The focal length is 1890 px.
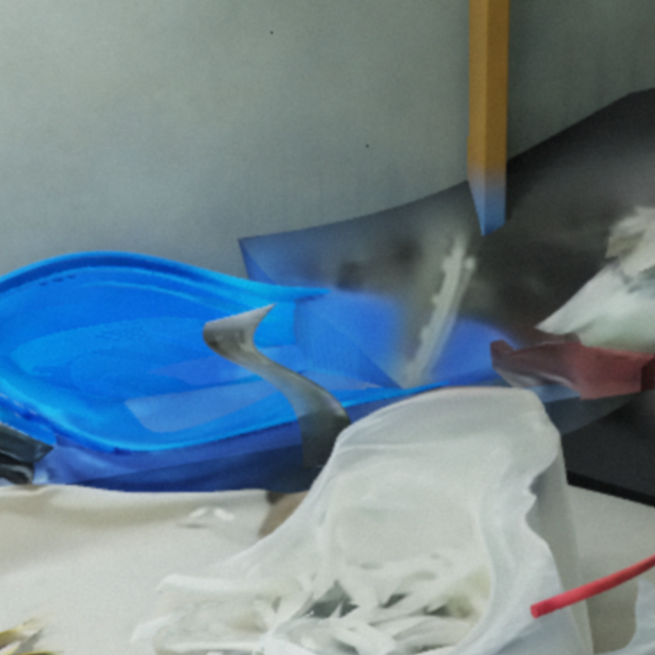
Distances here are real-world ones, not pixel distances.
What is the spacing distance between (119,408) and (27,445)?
0.592 ft

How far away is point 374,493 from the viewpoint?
6.059 ft

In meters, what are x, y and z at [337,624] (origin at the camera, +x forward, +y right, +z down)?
(1.869, 0.010, 0.294)

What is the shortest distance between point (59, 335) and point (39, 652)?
0.419 meters

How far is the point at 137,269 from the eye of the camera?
2.180 m

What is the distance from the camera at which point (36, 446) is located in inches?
82.05

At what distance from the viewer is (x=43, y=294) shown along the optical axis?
2157 mm

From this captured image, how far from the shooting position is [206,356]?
7.482 ft

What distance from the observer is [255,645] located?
186.1 centimetres

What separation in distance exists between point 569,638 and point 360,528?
282 mm

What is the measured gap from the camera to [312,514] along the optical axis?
1920 millimetres

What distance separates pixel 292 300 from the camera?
89.24 inches

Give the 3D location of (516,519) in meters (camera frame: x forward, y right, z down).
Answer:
(1.682, 0.169, 0.172)
